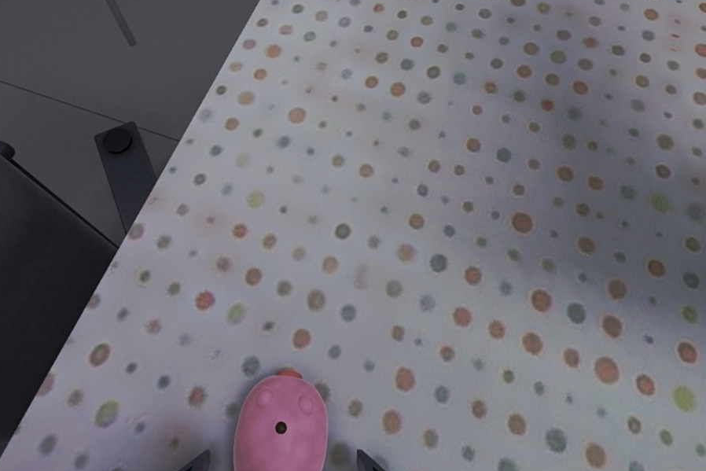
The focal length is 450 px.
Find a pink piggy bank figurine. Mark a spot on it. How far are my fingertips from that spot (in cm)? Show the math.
Where the fingertips would meet: at (283, 456), depth: about 14.4 cm
Pink piggy bank figurine: at (270, 428), depth: about 14.6 cm
Ahead = object depth - fingertip depth = 14.6 - 14.4 = 0.2 cm
Right of the fingertips: about -0.4 cm
Down from the fingertips: about -0.8 cm
Distance = sqrt(ahead^2 + right^2 + down^2) = sqrt(0.2^2 + (-0.4)^2 + (-0.8)^2) = 0.9 cm
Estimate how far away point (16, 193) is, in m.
0.18
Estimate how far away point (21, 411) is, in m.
0.24
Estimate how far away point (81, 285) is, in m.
0.25
